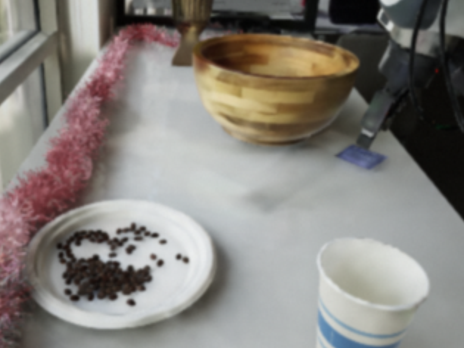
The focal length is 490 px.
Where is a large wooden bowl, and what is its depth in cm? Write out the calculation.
Pixel: (290, 98)
Endpoints: (197, 89), (352, 89)
Apparent span = 352 − 197 = 155 px
Actual span ≈ 25.9 cm
Depth = focal length × actual span ÷ apparent span = 490 × 25.9 ÷ 155 = 81.9 cm
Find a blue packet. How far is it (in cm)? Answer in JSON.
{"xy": [355, 157], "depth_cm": 83.0}
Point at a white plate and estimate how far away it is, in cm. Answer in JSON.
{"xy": [184, 233], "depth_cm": 61.9}
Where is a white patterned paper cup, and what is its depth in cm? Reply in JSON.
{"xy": [358, 277], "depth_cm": 46.5}
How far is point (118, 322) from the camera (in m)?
0.478
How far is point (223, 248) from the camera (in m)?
0.618
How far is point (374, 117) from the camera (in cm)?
72.1
